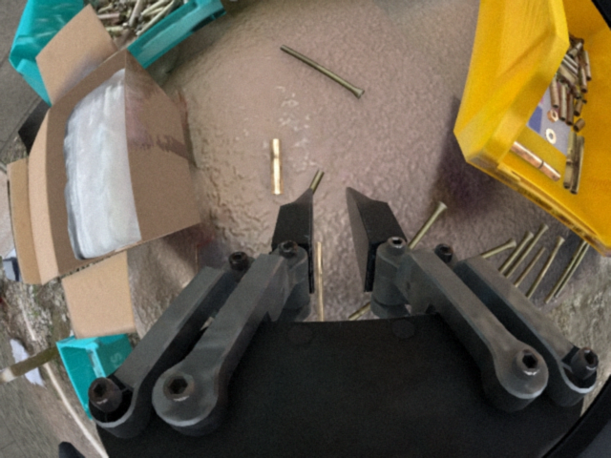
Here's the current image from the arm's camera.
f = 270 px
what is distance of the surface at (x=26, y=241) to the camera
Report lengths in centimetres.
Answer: around 15.0 cm
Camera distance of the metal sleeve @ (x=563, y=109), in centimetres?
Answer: around 13.5 cm
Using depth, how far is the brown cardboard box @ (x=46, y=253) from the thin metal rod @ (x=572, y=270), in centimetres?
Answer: around 41.5 cm
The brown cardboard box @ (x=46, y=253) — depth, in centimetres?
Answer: around 13.2 cm
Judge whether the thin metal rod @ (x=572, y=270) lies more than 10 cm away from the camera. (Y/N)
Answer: Y
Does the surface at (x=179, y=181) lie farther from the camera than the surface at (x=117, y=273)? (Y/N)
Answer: Y
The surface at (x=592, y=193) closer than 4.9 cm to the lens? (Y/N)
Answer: N
